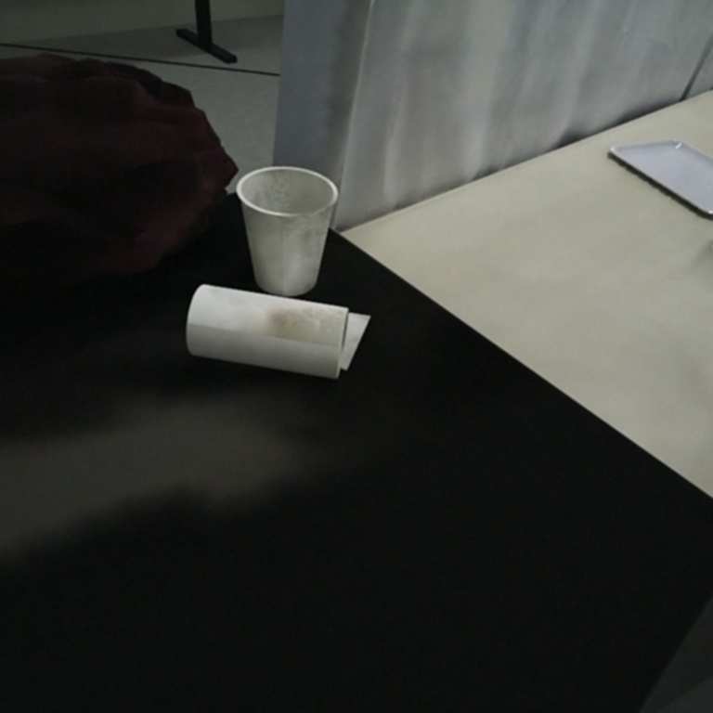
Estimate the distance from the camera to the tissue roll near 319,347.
0.373 m.

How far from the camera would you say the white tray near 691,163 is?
1.038 m.

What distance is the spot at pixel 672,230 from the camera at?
0.851 m.

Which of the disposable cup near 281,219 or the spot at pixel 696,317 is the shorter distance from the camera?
The disposable cup near 281,219.

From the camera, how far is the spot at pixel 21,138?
0.336 m.

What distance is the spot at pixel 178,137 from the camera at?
0.398 m.

